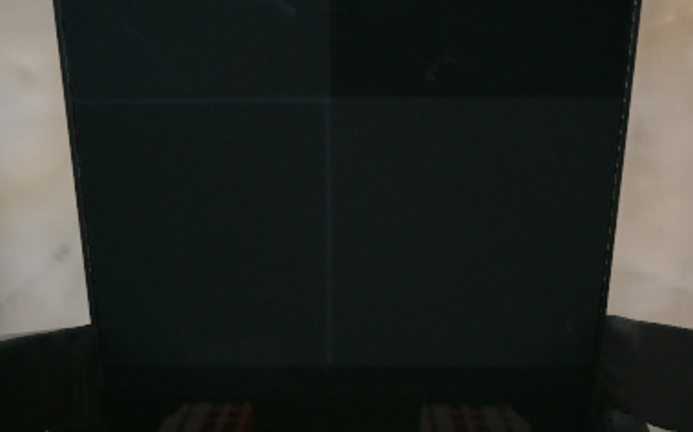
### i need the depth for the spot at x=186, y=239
3.6 in.

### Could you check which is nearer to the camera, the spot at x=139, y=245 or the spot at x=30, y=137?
The spot at x=139, y=245.

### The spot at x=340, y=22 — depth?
3.3 in.

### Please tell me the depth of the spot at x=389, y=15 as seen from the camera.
3.3 in.

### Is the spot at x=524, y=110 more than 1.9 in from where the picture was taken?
Yes.

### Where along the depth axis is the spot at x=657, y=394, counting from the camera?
3.2 in.

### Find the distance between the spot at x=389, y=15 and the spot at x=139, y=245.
1.7 in.

